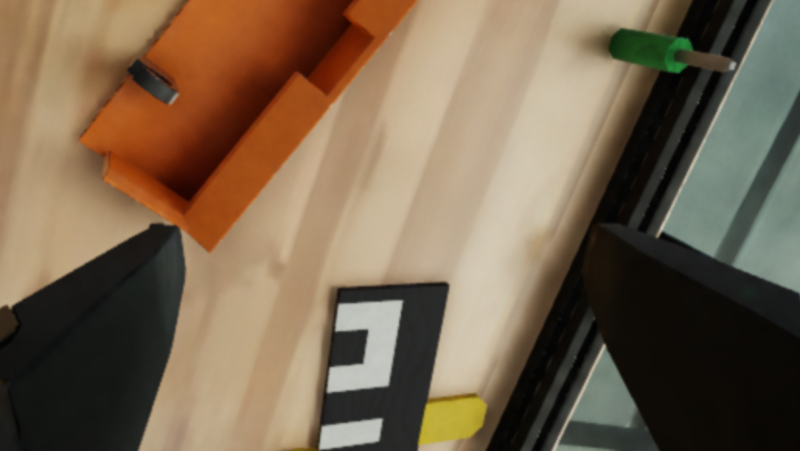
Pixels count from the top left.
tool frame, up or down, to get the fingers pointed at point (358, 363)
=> In the gripper frame, pointing straight at point (358, 363) requires the gripper to move down.
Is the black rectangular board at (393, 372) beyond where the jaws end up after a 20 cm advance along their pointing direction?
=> No
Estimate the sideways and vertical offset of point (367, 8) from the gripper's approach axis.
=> The in-plane displacement from the gripper axis to point (367, 8) amounts to 0.1 cm right and 2.7 cm up.
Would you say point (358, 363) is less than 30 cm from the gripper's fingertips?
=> Yes
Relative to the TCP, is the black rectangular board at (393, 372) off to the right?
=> Yes
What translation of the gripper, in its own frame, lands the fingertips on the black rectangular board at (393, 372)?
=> It's 1.7 cm right, 13.5 cm down and 12.8 cm forward.
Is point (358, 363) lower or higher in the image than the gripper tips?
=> In the image, point (358, 363) appears lower than the gripper tips.
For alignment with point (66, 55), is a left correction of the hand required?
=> Yes
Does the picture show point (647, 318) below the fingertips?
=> Yes.
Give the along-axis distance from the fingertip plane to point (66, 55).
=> Point (66, 55): 10.4 cm.
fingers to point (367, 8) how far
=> approx 11.2 cm
